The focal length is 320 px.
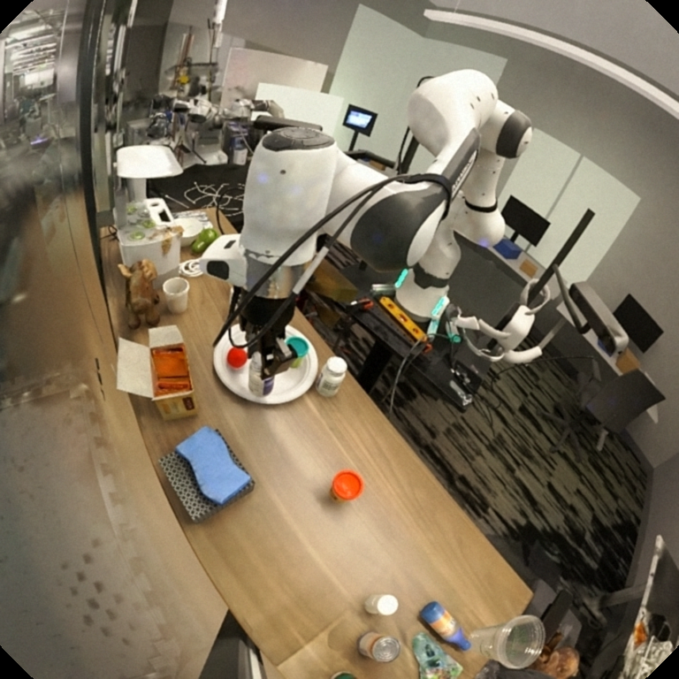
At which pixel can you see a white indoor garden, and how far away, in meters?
[162, 163], 0.558 meters

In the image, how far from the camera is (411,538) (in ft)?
1.56

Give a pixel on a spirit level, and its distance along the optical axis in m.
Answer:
(383, 301), 0.973 m

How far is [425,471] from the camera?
1.907 ft

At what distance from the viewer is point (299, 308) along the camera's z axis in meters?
2.03

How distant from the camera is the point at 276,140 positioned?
0.24 meters

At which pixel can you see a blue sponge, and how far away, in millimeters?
(220, 467), 403 millimeters

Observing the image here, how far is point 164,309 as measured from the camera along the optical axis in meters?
0.67

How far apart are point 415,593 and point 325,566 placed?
16.8 centimetres

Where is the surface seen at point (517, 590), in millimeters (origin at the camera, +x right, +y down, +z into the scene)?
(362, 509, 422)

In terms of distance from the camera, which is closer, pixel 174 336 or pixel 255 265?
pixel 255 265

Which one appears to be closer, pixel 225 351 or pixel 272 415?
pixel 272 415

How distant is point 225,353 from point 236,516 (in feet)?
1.08

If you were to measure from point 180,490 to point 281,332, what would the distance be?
0.902 ft

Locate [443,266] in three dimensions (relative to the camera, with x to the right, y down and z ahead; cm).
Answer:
(29.6, -20.8, 84.8)

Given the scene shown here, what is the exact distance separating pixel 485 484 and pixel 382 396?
0.94 meters

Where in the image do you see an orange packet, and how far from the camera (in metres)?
(173, 365), 0.530 metres

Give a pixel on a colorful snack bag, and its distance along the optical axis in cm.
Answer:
[430,657], 30.3 cm

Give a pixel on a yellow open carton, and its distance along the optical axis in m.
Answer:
(139, 371), 0.448 m

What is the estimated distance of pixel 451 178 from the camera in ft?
1.02

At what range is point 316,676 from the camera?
27.2 cm

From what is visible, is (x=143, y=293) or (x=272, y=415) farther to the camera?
(x=272, y=415)

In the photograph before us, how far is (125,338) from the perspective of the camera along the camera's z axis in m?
0.58
